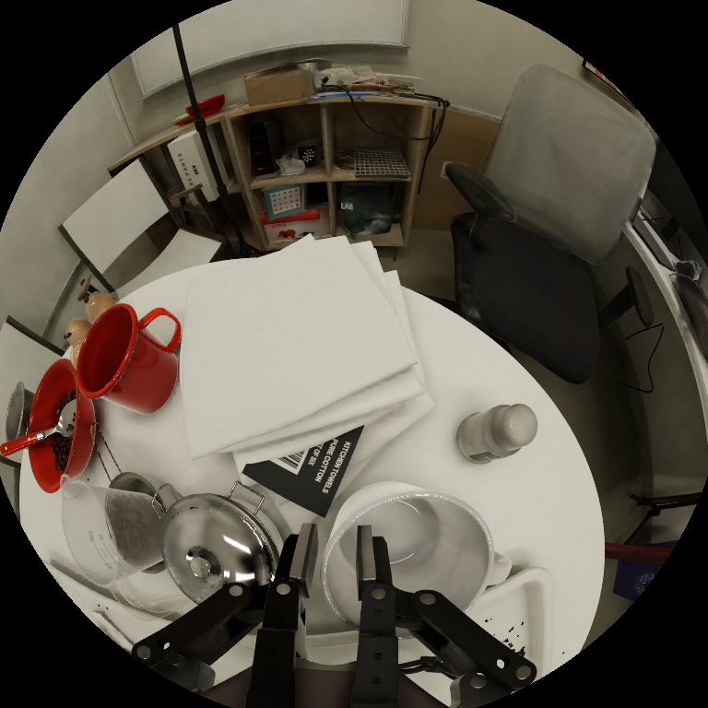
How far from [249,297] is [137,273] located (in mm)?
1411

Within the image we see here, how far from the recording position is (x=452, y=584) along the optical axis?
9.7 cm

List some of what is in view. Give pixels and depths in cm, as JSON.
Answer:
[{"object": "folded white cloths", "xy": [283, 333], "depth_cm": 15.7}, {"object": "red mug", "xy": [113, 340], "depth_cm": 18.6}, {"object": "office chair", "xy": [543, 196], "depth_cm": 57.4}, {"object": "clear plastic cup", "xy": [129, 535], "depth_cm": 9.8}, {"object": "black rectangular packaging", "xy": [314, 480], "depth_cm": 15.0}]

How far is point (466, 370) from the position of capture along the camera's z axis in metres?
0.226

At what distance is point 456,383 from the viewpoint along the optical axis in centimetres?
22.1

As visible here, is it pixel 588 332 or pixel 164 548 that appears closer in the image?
pixel 164 548

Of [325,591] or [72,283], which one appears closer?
[325,591]

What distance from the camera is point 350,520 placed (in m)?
0.094

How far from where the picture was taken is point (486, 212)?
18.22 inches

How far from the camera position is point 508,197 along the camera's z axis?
0.629 m

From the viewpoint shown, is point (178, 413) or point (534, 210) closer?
point (178, 413)

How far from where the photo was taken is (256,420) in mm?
138

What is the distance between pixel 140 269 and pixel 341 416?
1.522 metres

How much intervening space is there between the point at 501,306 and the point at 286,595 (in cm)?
63.1

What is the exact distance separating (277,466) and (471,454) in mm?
145

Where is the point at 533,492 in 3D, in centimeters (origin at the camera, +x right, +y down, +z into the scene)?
(16.5, 12.8, 17.3)

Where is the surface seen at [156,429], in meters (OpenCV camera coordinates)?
(-0.197, 0.075, 0.197)

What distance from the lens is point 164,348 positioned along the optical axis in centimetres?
20.6
